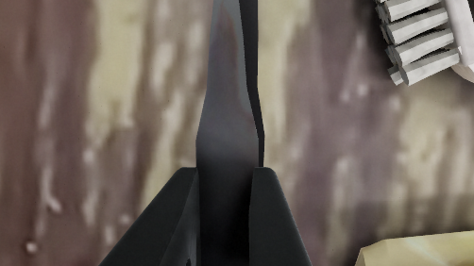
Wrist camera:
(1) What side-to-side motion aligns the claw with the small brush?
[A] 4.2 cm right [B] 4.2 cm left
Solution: A
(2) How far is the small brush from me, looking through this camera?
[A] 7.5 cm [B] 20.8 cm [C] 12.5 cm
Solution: C
